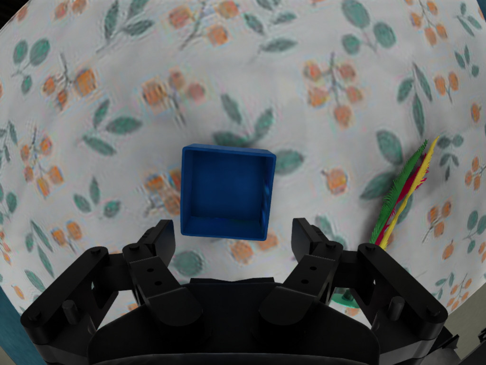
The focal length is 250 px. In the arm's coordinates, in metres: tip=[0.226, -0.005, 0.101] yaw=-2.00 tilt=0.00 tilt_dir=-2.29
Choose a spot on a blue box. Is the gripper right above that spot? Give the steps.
Blue box: pixel (219, 207)
Going straight down, the gripper lands at: (233, 207)
Error right in the image: about -0.011 m
Error up in the image: about -0.001 m
Image right, in the arm's axes = (cos(yaw), sin(yaw)) = (cos(-2.00), sin(-2.00)) = (-0.416, -0.909)
Image up, in the arm's axes = (-sin(yaw), cos(yaw)) = (0.909, -0.416)
Move = error right * image right + error up * image up = -0.011 * (-0.416, -0.909) + (-0.001) * (0.909, -0.416) = (0.004, 0.010) m
Target = tip + move = (0.226, -0.005) + (0.004, 0.010) = (0.230, 0.005) m
Distance to move = sqrt(0.004^2 + 0.010^2) = 0.011 m
Lined up (within 0.02 m)? 0.011 < 0.02, so yes
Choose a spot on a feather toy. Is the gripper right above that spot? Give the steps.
Feather toy: pixel (387, 211)
Going straight down, the gripper lands at: (233, 207)
Error right in the image: about 0.146 m
Error up in the image: about -0.008 m
Image right, in the arm's axes = (cos(yaw), sin(yaw)) = (cos(-2.00), sin(-2.00)) = (-0.416, -0.909)
Image up, in the arm's axes = (-sin(yaw), cos(yaw)) = (0.909, -0.416)
Move = error right * image right + error up * image up = 0.146 * (-0.416, -0.909) + (-0.008) * (0.909, -0.416) = (-0.068, -0.129) m
Target = tip + move = (0.226, -0.005) + (-0.068, -0.129) = (0.158, -0.134) m
Distance to move = sqrt((-0.068)^2 + (-0.129)^2) = 0.146 m
Lined up (within 0.02 m)? 0.146 >= 0.02, so no
